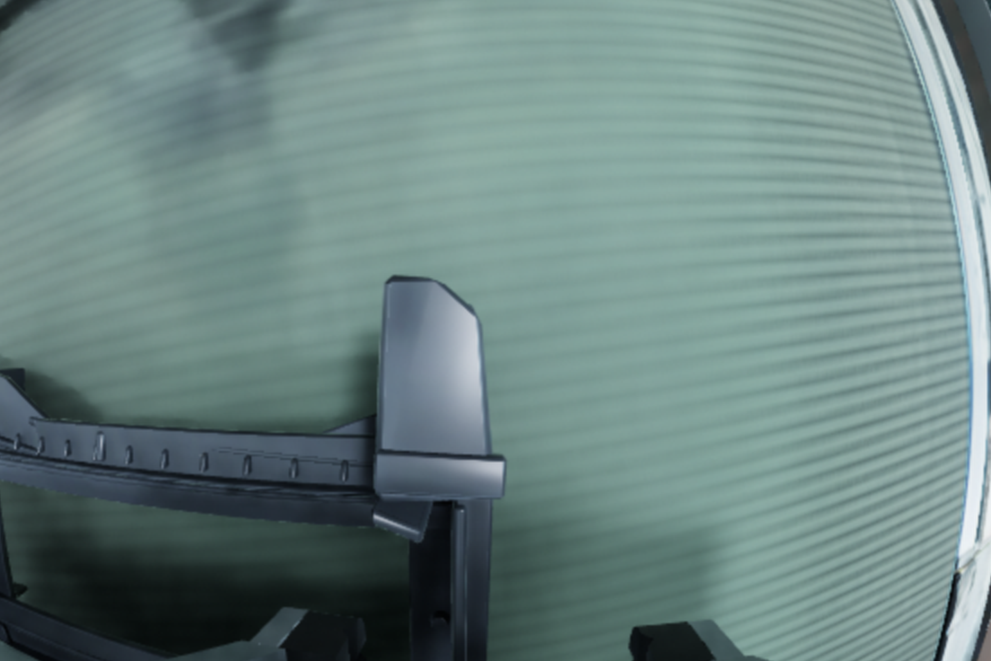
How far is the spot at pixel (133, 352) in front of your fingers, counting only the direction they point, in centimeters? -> about 4.0 centimeters
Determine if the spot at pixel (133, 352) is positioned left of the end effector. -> yep
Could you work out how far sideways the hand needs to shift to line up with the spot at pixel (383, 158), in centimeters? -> 3.1 centimeters to the left
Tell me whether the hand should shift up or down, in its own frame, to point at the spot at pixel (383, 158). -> up
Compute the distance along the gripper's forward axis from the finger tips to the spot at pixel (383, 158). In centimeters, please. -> about 4.4 centimeters
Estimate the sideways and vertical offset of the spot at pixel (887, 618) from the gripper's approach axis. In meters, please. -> 0.166 meters to the right and 0.052 meters down
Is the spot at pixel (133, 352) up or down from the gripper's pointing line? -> up
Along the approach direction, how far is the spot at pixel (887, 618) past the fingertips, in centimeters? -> about 7.6 centimeters
